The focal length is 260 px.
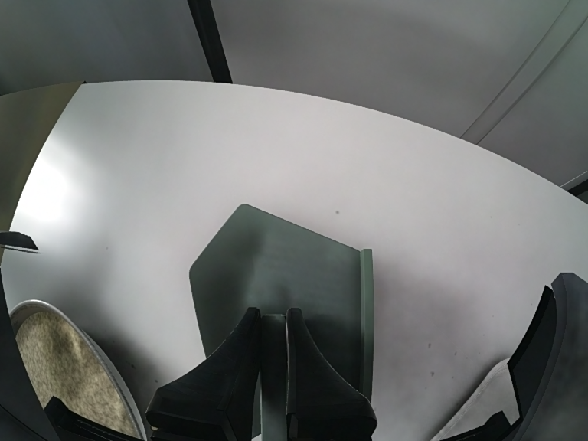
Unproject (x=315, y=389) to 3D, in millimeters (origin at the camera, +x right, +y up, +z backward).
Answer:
(6, -48, -64)

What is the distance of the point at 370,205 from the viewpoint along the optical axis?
0.203 metres

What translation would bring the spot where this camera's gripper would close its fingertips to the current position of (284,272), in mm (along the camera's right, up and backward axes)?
(5, 24, -12)

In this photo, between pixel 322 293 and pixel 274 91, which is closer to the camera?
pixel 322 293

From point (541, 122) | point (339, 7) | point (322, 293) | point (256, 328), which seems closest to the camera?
point (256, 328)

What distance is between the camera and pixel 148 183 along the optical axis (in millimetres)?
210

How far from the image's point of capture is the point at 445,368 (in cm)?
16.4

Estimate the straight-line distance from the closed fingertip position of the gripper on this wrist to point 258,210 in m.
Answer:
0.062

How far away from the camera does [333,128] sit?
8.82 inches

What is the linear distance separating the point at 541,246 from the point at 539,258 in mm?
14

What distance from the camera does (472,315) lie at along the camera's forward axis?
0.175 m

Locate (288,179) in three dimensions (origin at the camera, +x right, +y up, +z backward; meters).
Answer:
(-0.005, 0.033, -0.209)

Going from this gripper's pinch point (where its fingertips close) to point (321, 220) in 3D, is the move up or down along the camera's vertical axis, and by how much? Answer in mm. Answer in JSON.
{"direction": "up", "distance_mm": 51}

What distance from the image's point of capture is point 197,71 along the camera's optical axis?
747 mm

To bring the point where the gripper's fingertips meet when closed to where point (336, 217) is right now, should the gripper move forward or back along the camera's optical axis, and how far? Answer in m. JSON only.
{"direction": "forward", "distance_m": 0.076}

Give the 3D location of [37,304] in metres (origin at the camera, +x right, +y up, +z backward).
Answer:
(-0.221, -0.072, -0.139)

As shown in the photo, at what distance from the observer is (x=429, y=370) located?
164 millimetres

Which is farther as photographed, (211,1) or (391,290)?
(211,1)

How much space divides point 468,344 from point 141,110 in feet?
1.279

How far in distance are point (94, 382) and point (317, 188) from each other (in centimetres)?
24.4

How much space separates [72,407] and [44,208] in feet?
0.707

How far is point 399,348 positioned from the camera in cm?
17.1

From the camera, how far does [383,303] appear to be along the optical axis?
0.594ft

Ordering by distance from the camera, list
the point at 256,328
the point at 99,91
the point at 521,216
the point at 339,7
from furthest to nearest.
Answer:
1. the point at 339,7
2. the point at 99,91
3. the point at 521,216
4. the point at 256,328

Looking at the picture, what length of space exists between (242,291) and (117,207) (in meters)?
0.161

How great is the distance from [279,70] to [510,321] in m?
0.796

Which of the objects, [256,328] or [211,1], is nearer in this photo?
[256,328]
